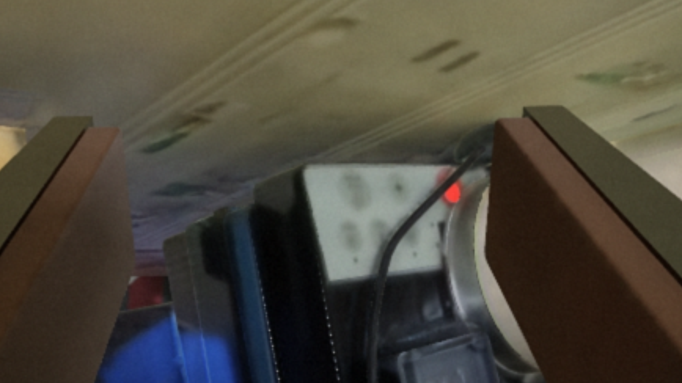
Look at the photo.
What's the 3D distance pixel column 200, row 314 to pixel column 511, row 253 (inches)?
22.7 in.

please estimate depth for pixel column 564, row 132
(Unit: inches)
2.9 in.

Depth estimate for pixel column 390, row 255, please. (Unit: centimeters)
56.3 cm.

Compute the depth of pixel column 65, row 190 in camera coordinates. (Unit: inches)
2.5 in.

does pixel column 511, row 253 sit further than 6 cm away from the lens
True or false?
True.

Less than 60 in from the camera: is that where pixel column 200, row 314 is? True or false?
True.

